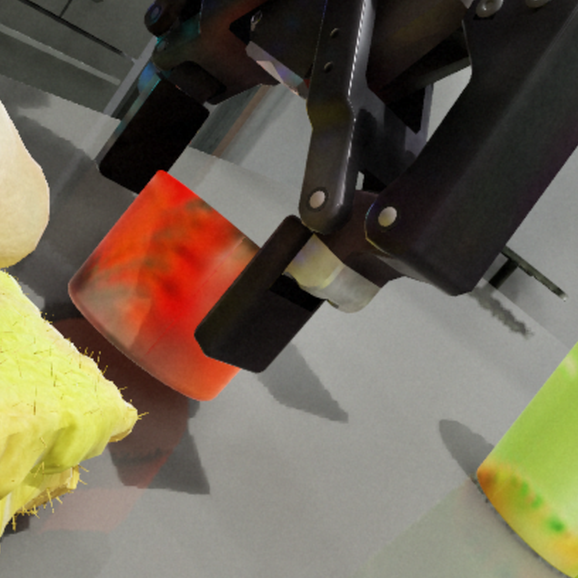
Query: How far is pixel (473,116) from where the picture was taken?
Result: Roughly 11.4 cm.
Query: I want to know how far pixel (259,336) is from the camera.
Result: Roughly 14.9 cm.
Query: Is pixel (575,563) less than 60 cm from the camera? True or false?
Result: True.
Query: Estimate the camera's range to pixel (325,23).
Result: Roughly 14.4 cm.
Query: Where along the depth axis is pixel (570,102), counting from the camera?
Result: Roughly 11.9 cm.
Query: For this image, determine the depth of pixel (486,101).
Result: Roughly 11.3 cm.
Query: Could you estimate how far pixel (264,254) is from the camera?
Result: Roughly 14.1 cm.
